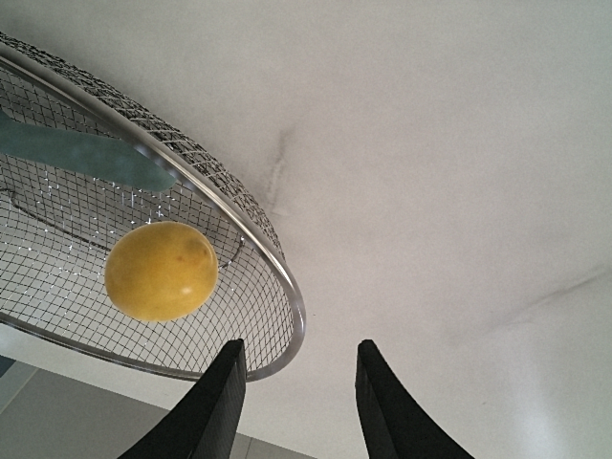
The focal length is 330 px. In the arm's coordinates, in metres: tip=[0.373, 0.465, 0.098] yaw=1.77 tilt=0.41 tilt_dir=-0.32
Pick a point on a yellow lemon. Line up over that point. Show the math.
Yellow lemon: pixel (142, 279)
Going straight down, the gripper lands at: (333, 222)
Error right in the image ≈ -0.086 m
Error up in the image ≈ -0.002 m
Image right, in the arm's axes = (cos(yaw), sin(yaw)) = (cos(1.77), sin(1.77)) = (-0.198, 0.980)
Image up, in the arm's axes = (-sin(yaw), cos(yaw)) = (-0.980, -0.198)
Move = error right * image right + error up * image up = -0.086 * (-0.198, 0.980) + (-0.002) * (-0.980, -0.198) = (0.019, -0.084) m
Goal = tip + move = (0.373, 0.465) + (0.019, -0.084) = (0.392, 0.381) m
Length of the move = sqrt(0.019^2 + (-0.084)^2) = 0.086 m
Lined up before the move (within 0.02 m)? 0.086 >= 0.02, so no
